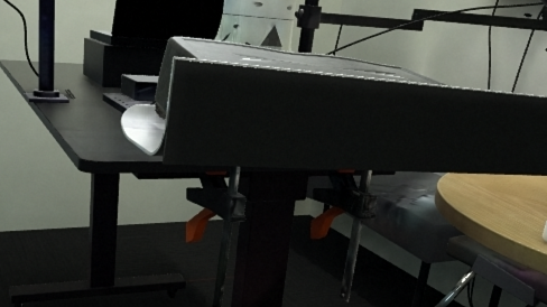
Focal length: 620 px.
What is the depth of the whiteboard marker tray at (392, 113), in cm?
23.9
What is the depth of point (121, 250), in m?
2.542
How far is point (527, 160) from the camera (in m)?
0.282
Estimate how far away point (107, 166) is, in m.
0.755
